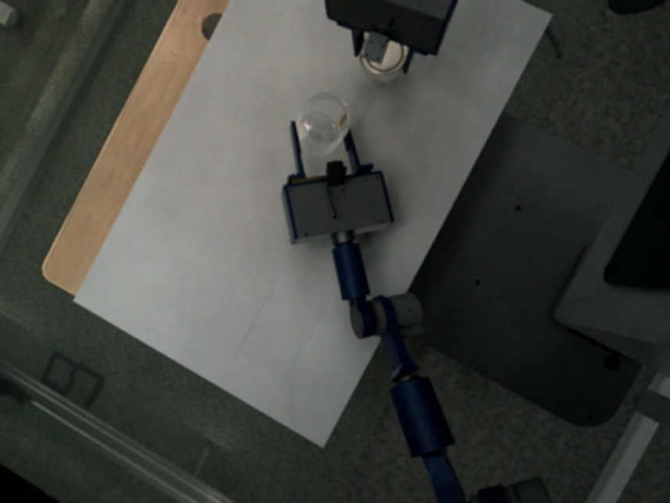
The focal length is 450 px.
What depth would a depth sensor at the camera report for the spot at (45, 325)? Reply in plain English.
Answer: The camera is 140.4cm from the spot at (45, 325).
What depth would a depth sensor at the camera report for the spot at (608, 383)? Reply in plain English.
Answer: The camera is 95.0cm from the spot at (608, 383).
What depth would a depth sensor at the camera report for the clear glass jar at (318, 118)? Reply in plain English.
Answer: The camera is 73.6cm from the clear glass jar at (318, 118).
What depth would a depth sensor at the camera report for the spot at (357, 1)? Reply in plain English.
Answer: The camera is 53.6cm from the spot at (357, 1).
